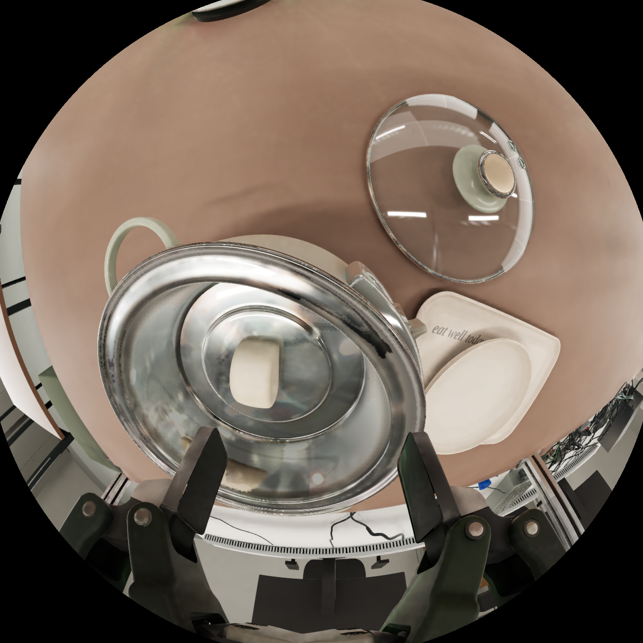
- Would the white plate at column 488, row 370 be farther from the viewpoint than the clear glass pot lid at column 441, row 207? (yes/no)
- Yes.
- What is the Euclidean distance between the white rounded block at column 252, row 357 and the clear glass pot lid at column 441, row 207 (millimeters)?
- 209 mm.
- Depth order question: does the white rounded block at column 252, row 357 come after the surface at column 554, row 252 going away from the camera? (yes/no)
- No.
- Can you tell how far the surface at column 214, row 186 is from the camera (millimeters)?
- 196 mm.
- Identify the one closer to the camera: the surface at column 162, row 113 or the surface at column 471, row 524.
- The surface at column 471, row 524.
